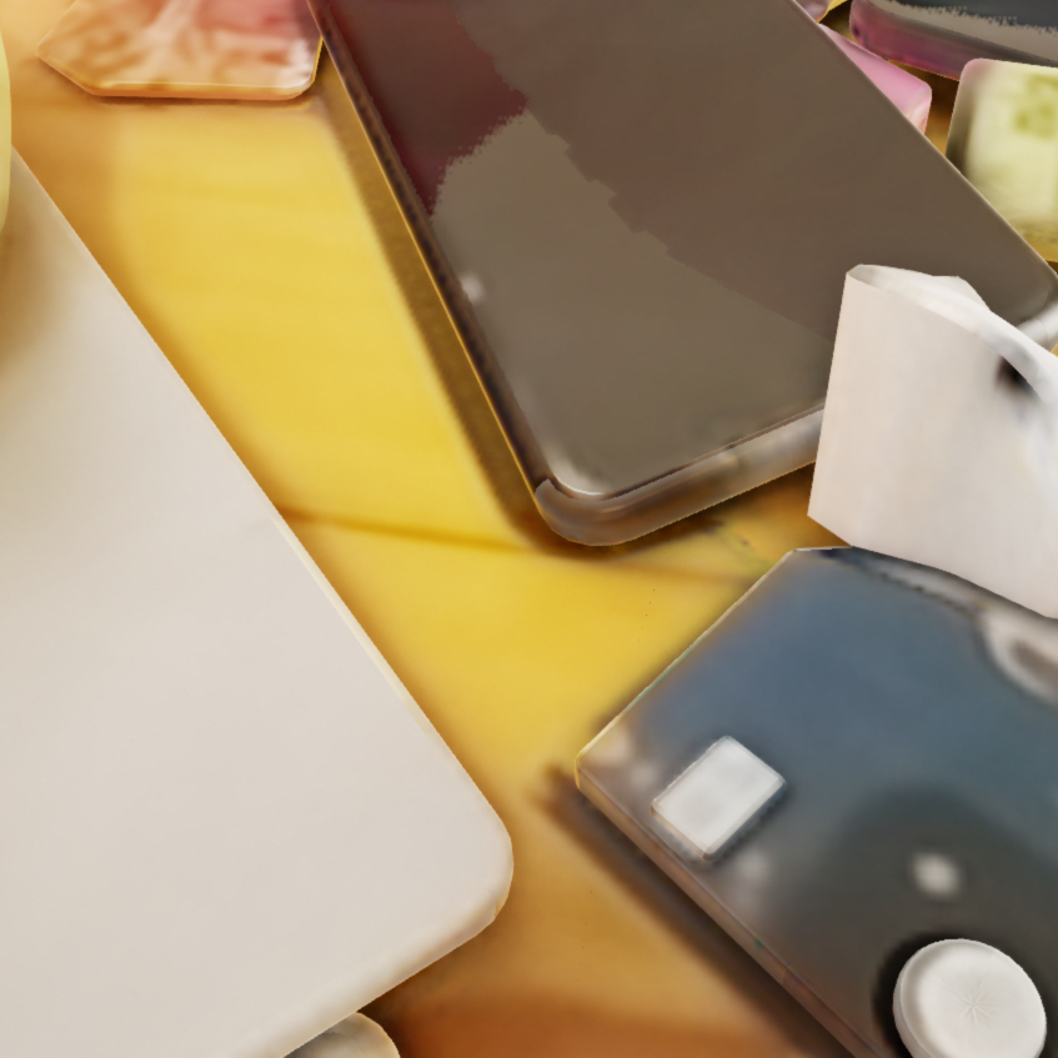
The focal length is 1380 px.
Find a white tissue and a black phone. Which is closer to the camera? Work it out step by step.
White tissue: at (1021, 437), depth ≈ 15.6 cm
Black phone: at (631, 187), depth ≈ 22.4 cm
Compare the depths: 15.6 < 22.4
Closer: white tissue
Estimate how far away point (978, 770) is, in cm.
15.9
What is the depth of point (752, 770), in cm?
15.8
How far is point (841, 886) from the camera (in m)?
0.15
